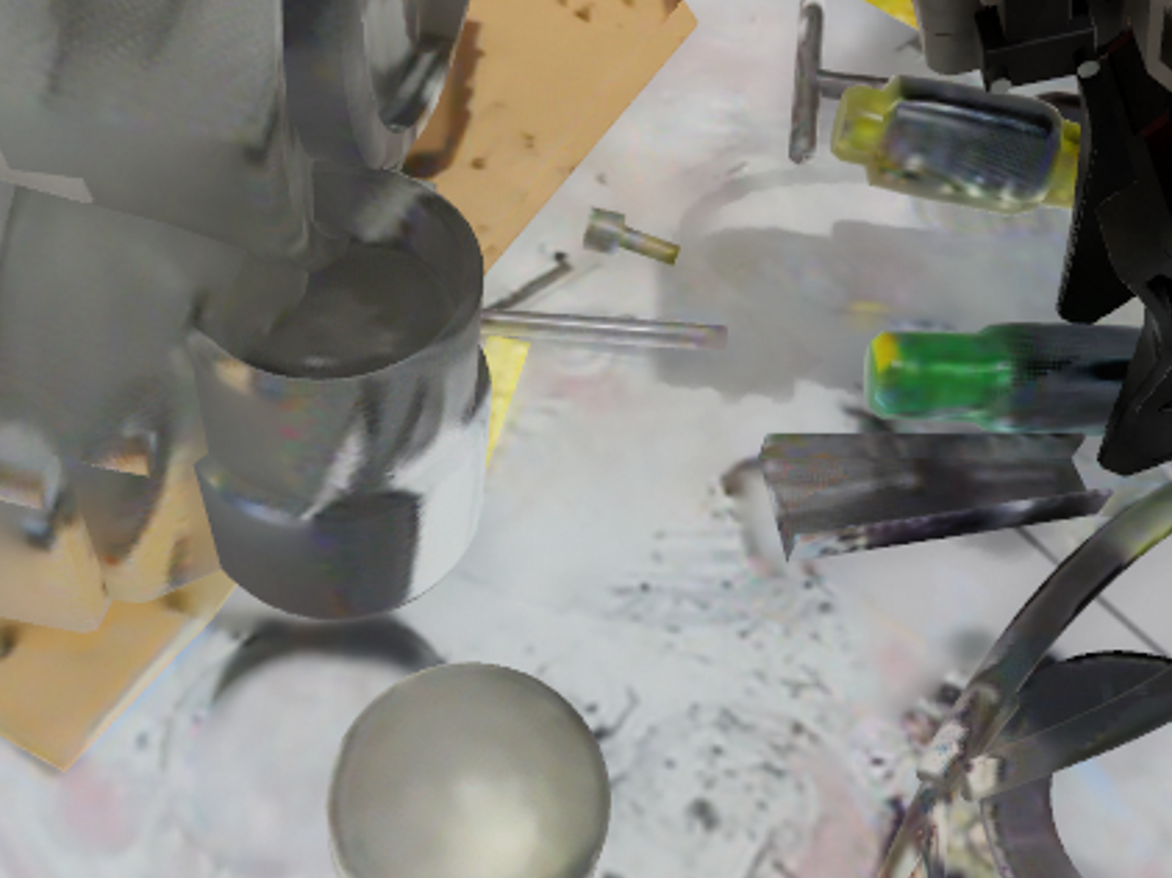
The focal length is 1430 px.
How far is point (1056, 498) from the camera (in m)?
0.399
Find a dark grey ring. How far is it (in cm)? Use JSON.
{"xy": [1028, 868], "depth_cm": 34.9}
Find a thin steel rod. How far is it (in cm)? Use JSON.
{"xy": [651, 329], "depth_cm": 43.1}
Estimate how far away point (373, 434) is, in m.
0.306
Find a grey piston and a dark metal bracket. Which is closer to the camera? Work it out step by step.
Grey piston: pixel (487, 807), depth ≈ 28.5 cm
Dark metal bracket: pixel (798, 470), depth ≈ 41.1 cm
Depths: 28.5 < 41.1
Closer to the camera: grey piston
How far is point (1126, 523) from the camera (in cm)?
39.5
